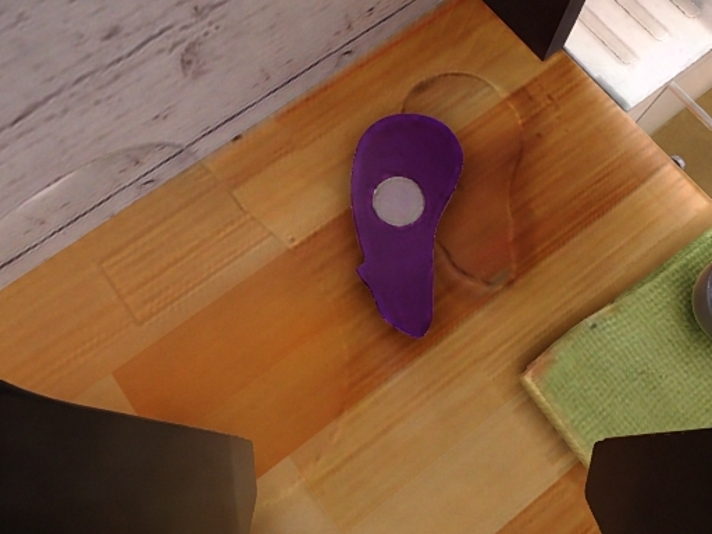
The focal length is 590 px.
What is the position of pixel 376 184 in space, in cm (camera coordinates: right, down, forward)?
(0.7, -3.0, 21.5)

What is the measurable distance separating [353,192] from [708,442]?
0.526ft

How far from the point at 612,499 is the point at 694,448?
0.03 metres

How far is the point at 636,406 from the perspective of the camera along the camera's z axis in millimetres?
190

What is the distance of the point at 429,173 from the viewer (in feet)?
0.71

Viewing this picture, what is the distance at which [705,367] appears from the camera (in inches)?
7.67

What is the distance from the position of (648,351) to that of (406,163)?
0.343ft

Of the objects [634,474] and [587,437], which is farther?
[587,437]

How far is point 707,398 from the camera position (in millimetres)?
192

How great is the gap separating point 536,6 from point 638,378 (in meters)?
0.14

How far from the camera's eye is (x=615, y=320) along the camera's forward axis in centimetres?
20.0

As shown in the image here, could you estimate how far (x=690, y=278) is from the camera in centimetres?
20.4

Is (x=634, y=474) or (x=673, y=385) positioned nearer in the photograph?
(x=634, y=474)

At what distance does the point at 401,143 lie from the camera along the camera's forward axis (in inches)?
8.63

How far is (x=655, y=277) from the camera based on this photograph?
0.672 feet

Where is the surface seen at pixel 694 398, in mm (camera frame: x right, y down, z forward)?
(110, 43, 192)

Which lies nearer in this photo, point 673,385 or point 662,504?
point 662,504
